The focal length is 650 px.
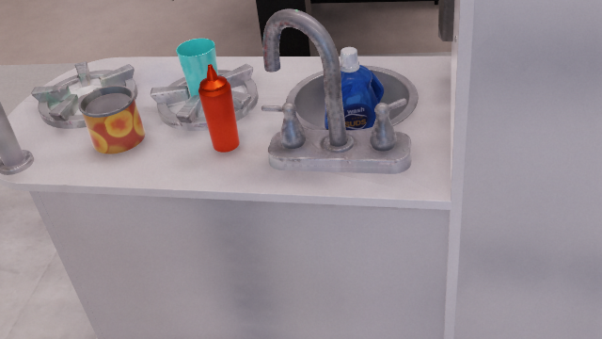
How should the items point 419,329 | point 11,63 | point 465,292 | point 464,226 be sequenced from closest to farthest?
1. point 464,226
2. point 465,292
3. point 419,329
4. point 11,63

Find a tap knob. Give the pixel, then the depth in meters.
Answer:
(290, 124), 0.708 meters

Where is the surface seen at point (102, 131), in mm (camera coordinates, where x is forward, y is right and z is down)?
(761, -231, -44)

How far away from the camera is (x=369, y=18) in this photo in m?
2.042

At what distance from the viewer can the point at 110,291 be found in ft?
2.805

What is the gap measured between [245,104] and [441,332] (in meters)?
0.367

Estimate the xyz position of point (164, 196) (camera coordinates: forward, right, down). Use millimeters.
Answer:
(723, -152, 30)

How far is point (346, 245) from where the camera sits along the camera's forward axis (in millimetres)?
727

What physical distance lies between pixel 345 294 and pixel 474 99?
0.308 meters

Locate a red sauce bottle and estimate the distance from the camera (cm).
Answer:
(222,116), 72.5 cm

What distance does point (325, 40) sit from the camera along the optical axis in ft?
2.107

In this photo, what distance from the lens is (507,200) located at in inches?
25.15

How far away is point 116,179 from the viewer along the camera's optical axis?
0.740m

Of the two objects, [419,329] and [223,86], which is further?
[419,329]

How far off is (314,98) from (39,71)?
1.392m

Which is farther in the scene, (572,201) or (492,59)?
(572,201)

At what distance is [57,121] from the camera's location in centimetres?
83.4

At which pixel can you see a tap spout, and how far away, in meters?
(273, 24), 0.671 meters

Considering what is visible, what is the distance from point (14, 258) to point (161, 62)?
2.045ft

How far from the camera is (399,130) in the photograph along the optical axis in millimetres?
758
